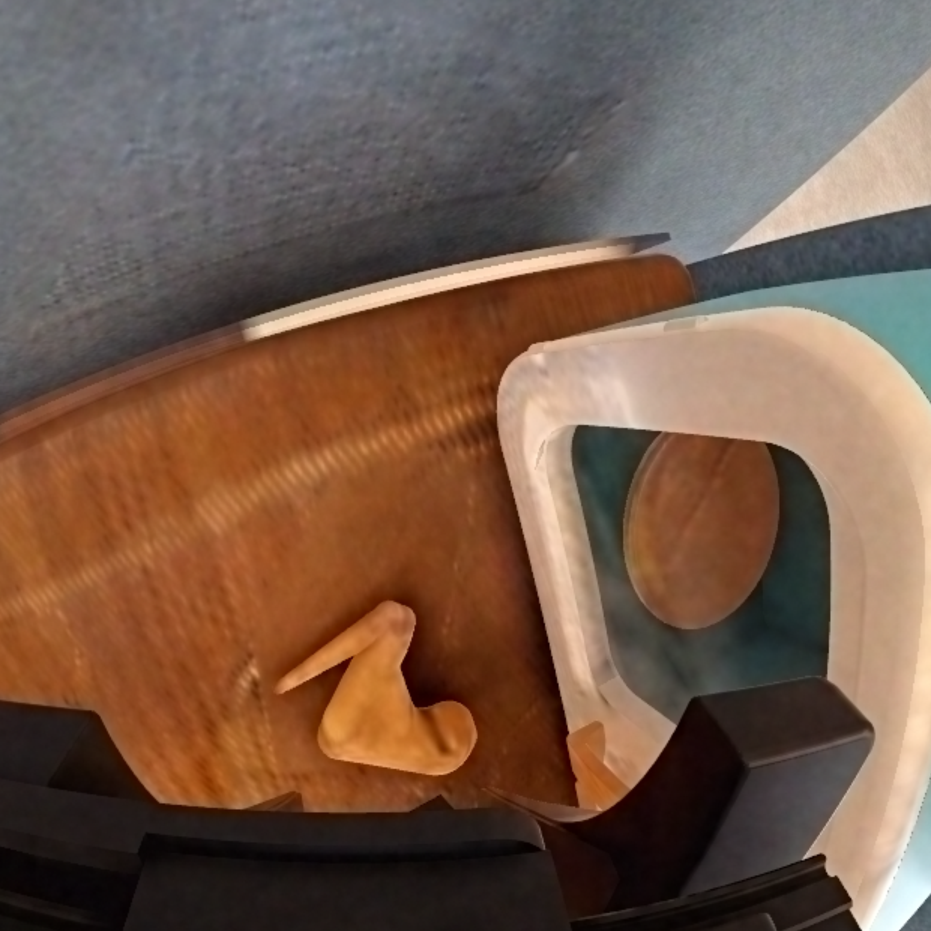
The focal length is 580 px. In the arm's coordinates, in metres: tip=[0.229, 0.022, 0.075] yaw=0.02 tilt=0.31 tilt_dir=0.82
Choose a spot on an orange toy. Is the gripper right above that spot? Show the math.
Orange toy: at (413, 736)
Spot straight below the gripper: (367, 743)
Gap right in the picture ≈ 0.015 m
Gap up in the picture ≈ 0.001 m
Picture right, in the arm's axes = (cos(yaw), sin(yaw)) = (cos(0.02), sin(0.02)) = (1.000, 0.020)
Picture up, in the arm's axes = (-sin(yaw), cos(yaw)) = (-0.020, 1.000)
Move = gap right × picture right + gap up × picture up = 0.015 × (1.000, 0.020) + 0.001 × (-0.020, 1.000) = (0.015, 0.001) m
Target = tip + move = (0.229, 0.022) + (0.015, 0.001) = (0.244, 0.023) m
Distance to move = √(0.015² + 0.001²) = 0.015 m
Lined up (within 0.02 m)? 0.015 < 0.02, so yes
